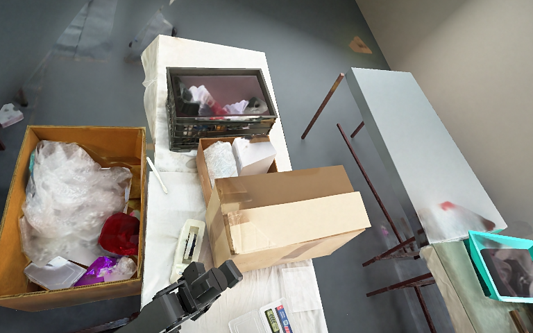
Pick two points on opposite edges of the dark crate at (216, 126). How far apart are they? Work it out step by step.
Physical span ≈ 44.5 cm
Edges: (167, 109), (273, 104)
Span in the image = sqrt((273 - 167)^2 + (109 - 104)^2) = 106 px
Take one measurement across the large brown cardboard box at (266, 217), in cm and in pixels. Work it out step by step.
Physical span ≈ 54.0 cm
Edges: (207, 229), (362, 199)
Span in the image = sqrt((362 - 207)^2 + (229 - 199)^2) = 158 px
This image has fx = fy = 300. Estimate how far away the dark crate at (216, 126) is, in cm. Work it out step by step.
Depth = focal length * physical span / span in the image = 300 * 44.5 / 106 = 125.9 cm
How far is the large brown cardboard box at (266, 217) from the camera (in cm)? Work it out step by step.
Depth = focal length * physical span / span in the image = 300 * 54.0 / 158 = 102.5 cm
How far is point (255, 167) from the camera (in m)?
1.17
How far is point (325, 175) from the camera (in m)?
1.05
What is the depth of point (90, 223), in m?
1.20
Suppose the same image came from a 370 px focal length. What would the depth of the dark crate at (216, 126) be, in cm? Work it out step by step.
Depth = focal length * physical span / span in the image = 370 * 44.5 / 106 = 155.3 cm
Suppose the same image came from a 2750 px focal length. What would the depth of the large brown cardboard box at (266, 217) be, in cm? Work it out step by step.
Depth = focal length * physical span / span in the image = 2750 * 54.0 / 158 = 939.9 cm
